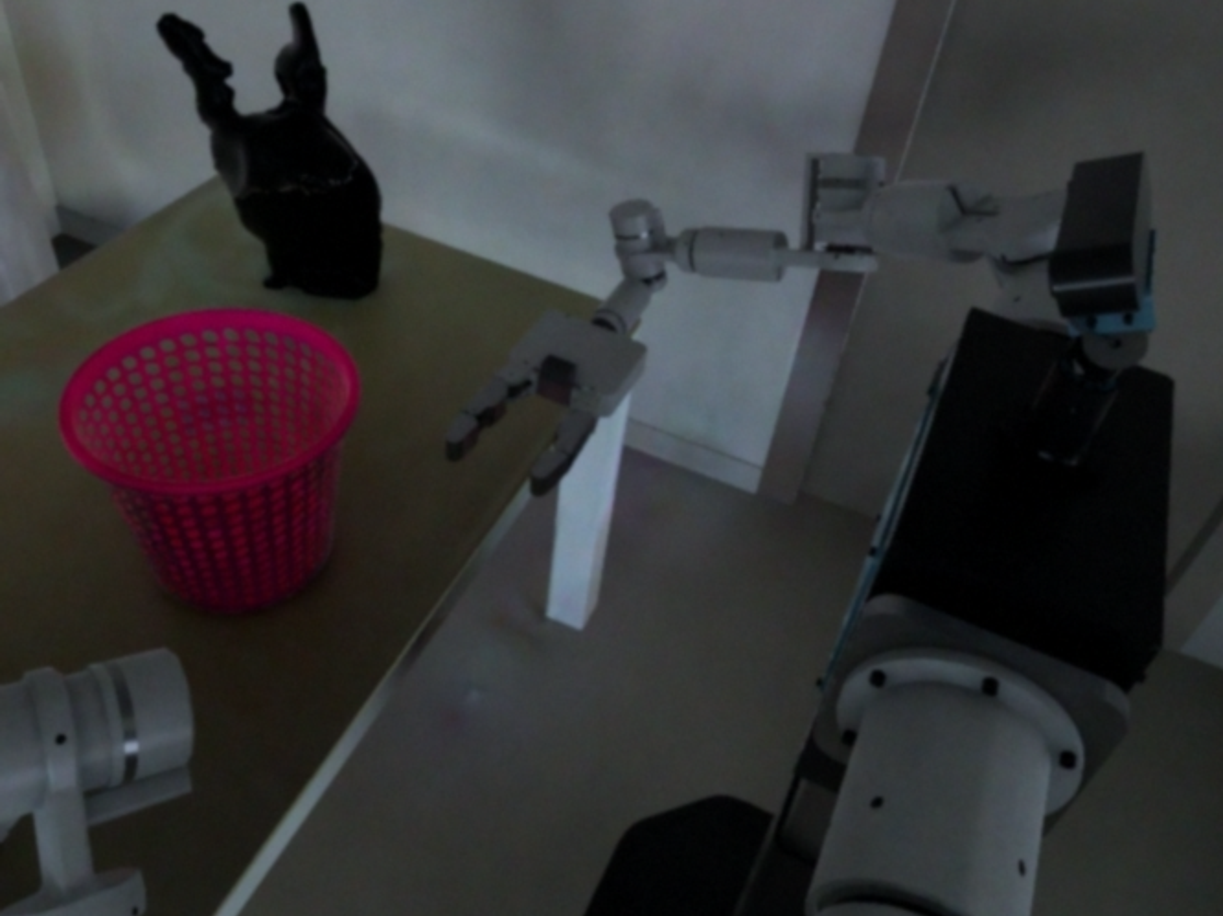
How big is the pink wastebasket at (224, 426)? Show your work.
True span ≈ 33.0 cm
Edges: (152, 320), (321, 568)
Span in pixels = sqrt((321 - 152)^2 + (568 - 320)^2) = 300 px
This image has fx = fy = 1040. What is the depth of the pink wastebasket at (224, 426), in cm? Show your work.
Depth = focal length * true span / span in pixels = 1040 * 33.0 / 300 = 114.4 cm
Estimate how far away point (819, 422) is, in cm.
234.2
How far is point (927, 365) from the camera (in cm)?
217.7
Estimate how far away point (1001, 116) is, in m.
1.828
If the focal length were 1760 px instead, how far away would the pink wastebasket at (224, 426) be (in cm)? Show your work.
Depth = focal length * true span / span in pixels = 1760 * 33.0 / 300 = 193.6 cm
